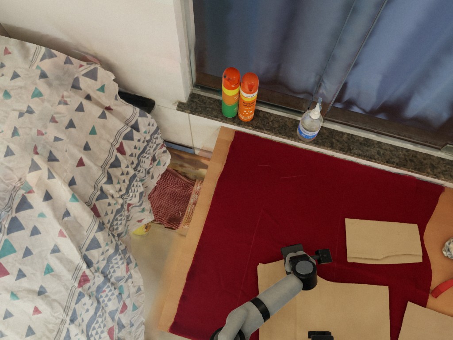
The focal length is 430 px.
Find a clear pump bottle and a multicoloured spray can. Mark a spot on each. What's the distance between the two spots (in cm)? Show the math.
Clear pump bottle: pixel (309, 123), depth ≈ 135.9 cm
Multicoloured spray can: pixel (228, 98), depth ≈ 136.1 cm
Offset across the image ≈ 27.1 cm
Depth offset = 136.1 − 135.9 = 0.2 cm
Distance = √(offset across the image² + depth offset²) = √(27.1² + 0.2²) = 27.1 cm
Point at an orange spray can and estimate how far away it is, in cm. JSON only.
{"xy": [249, 108], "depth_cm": 139.3}
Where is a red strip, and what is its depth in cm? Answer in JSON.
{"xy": [444, 288], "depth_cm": 141.8}
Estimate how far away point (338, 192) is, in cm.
151.8
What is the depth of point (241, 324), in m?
1.022
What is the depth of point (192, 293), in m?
1.396
